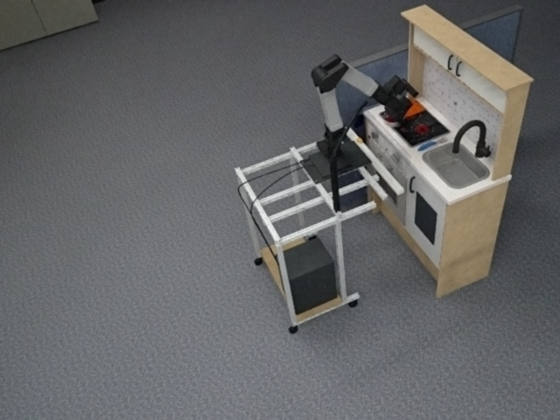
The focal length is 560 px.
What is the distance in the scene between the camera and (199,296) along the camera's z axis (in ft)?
9.017

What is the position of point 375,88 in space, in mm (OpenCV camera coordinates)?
(365, -462, 2147)

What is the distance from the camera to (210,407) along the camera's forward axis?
234.2 centimetres

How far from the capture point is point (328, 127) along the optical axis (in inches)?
87.50

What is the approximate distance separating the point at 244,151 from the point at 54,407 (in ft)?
5.787

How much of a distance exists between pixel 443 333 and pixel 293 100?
6.397 ft

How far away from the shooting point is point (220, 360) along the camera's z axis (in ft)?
8.159

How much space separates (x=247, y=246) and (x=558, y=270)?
1493 millimetres

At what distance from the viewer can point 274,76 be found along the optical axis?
13.154 ft

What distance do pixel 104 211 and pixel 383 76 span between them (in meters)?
1.754

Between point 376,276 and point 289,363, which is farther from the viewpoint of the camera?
point 376,276

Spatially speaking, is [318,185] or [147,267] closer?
[318,185]

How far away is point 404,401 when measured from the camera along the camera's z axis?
7.392 feet

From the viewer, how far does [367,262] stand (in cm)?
275.5

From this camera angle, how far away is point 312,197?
3118 mm

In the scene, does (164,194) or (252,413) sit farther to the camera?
(164,194)

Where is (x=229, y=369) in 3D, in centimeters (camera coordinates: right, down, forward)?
(-21.9, 69.5, 245.1)
